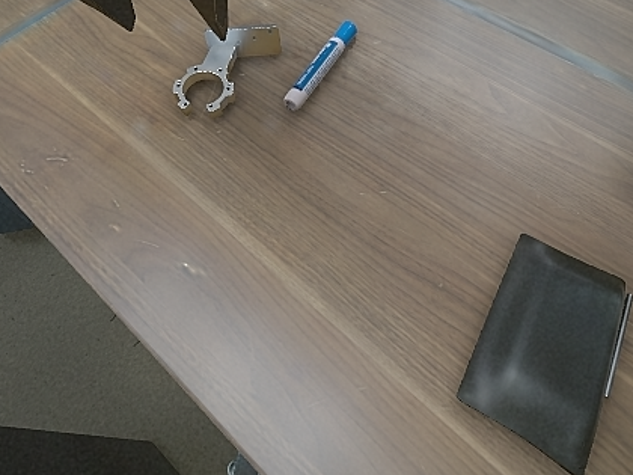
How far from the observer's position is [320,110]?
1.478 feet

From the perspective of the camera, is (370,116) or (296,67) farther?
(296,67)

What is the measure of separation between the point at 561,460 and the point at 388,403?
4.45 inches

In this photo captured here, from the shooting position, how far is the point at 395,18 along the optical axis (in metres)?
0.50

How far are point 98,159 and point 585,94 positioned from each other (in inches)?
18.34

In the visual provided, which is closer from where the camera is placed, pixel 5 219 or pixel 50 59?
pixel 50 59

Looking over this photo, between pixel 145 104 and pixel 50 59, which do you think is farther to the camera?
pixel 50 59

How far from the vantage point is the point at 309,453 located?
1.074 ft

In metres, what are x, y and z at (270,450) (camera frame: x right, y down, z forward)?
(-0.031, 0.144, 0.329)

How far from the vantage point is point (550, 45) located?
471mm

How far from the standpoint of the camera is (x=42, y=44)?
508 millimetres

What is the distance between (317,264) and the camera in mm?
384

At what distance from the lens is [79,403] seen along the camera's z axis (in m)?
1.20

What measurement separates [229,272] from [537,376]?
0.24 meters

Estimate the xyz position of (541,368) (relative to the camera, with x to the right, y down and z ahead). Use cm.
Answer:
(15.1, 8.7, 32.2)

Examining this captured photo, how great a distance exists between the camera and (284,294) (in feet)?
1.23

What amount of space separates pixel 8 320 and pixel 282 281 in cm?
123.8
